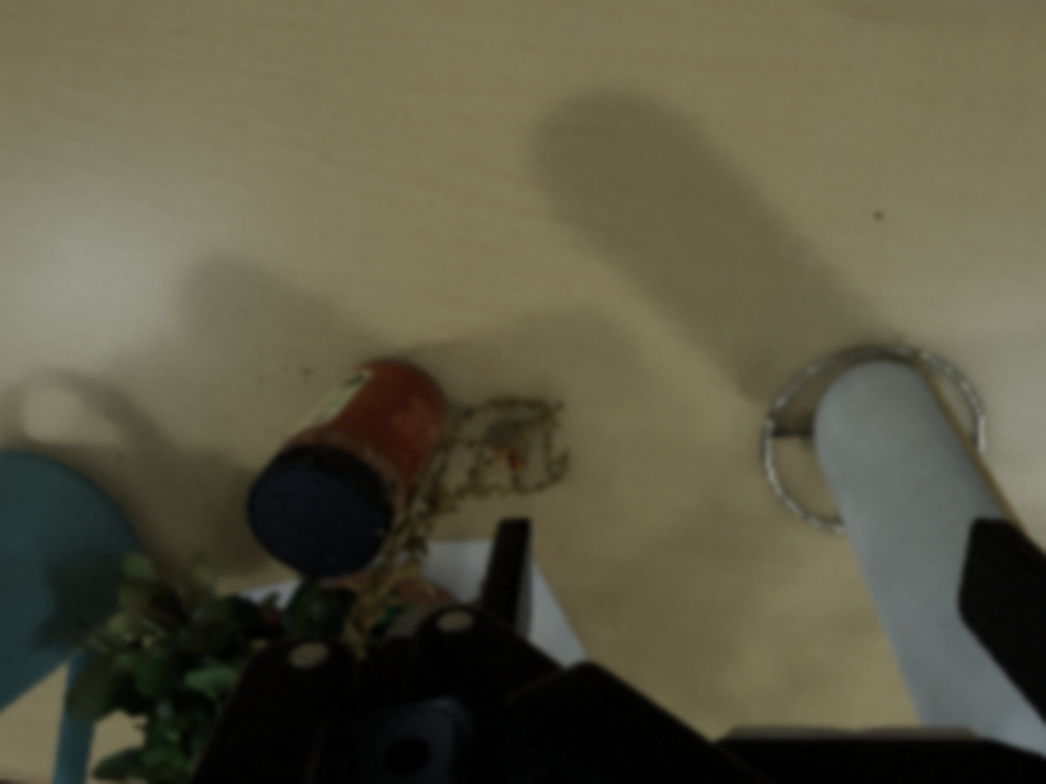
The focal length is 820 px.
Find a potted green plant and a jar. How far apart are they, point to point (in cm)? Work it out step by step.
Potted green plant: at (222, 635), depth ≈ 43.5 cm
Jar: at (418, 411), depth ≈ 48.2 cm
Offset in the image plane ≈ 15.2 cm
Depth offset = 48.2 - 43.5 = 4.7 cm
Total distance = sqrt(offset in the image plane^2 + depth offset^2) = sqrt(15.2^2 + 4.7^2) = 15.9 cm
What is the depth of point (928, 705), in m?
0.292
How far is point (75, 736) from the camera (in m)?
0.569
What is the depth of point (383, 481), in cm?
42.3
